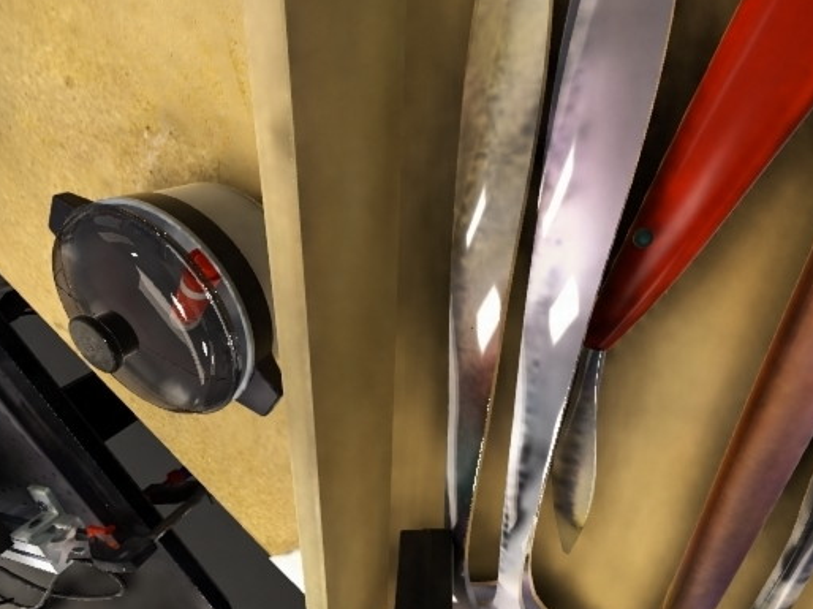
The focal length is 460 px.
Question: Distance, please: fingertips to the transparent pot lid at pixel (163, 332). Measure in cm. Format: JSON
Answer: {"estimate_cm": 17.5}

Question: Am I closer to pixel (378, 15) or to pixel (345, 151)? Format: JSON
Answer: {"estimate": "pixel (345, 151)"}

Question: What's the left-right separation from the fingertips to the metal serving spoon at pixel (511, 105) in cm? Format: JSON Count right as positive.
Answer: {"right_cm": 1.6}

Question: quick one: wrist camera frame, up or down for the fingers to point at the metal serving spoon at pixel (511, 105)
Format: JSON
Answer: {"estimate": "up"}

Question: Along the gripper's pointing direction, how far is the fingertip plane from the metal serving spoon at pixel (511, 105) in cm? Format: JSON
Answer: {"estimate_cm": 1.0}

